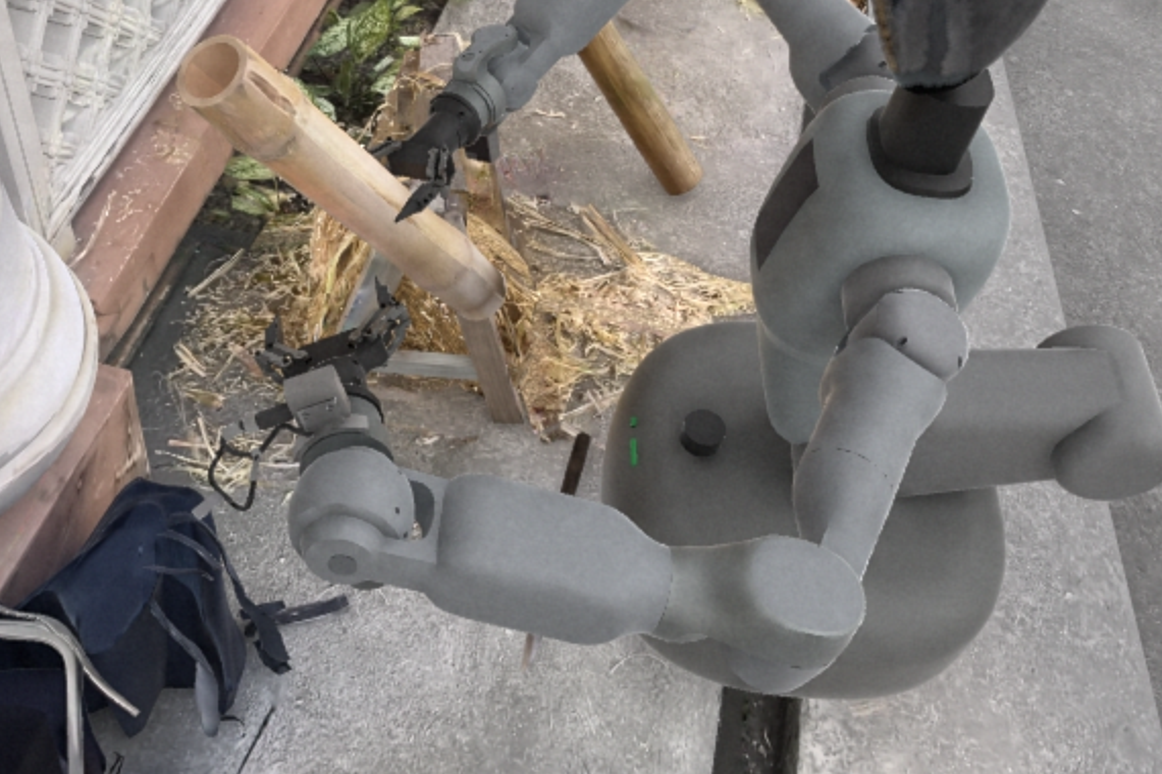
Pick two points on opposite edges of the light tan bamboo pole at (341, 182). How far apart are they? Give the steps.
True span ≈ 7.7 cm
Edges: (319, 207), (368, 153)
Span in the image = sqrt((368 - 319)^2 + (207 - 153)^2) = 73 px
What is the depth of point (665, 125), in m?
2.312
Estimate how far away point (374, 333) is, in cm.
108.1
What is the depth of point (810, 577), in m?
0.951
